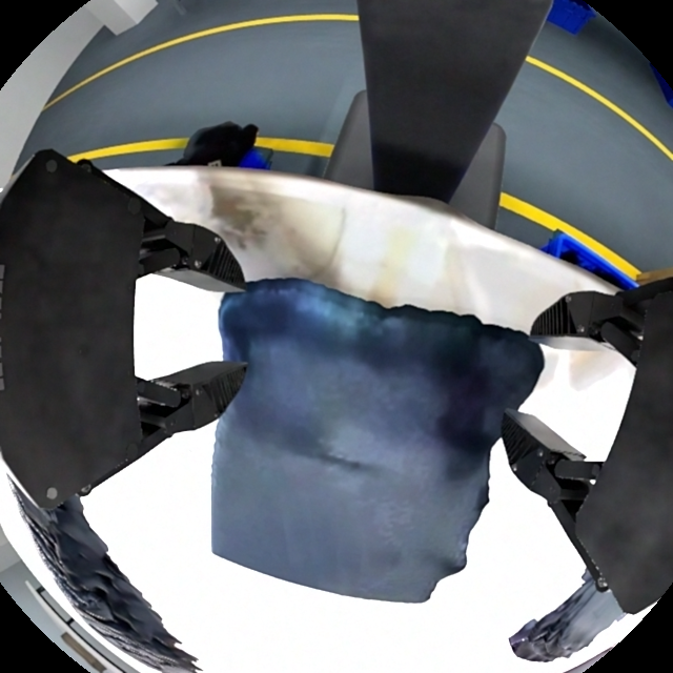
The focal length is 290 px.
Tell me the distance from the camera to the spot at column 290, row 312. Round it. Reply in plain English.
The estimated depth of the spot at column 290, row 312 from the camera is 8 in.
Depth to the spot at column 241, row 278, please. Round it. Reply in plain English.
Looking through the camera, the spot at column 241, row 278 is about 6 in away.
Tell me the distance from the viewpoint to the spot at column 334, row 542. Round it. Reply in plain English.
The camera is separated from the spot at column 334, row 542 by 8 in.
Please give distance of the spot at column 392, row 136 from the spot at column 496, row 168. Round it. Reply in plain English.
The distance separating the spot at column 392, row 136 and the spot at column 496, row 168 is roughly 17 in.
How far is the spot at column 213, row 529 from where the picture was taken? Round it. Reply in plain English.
Seen from the camera, the spot at column 213, row 529 lies at a depth of 9 in.
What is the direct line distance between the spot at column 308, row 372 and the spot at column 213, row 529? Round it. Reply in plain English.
As the crow flies, the spot at column 308, row 372 to the spot at column 213, row 529 is 8 in.
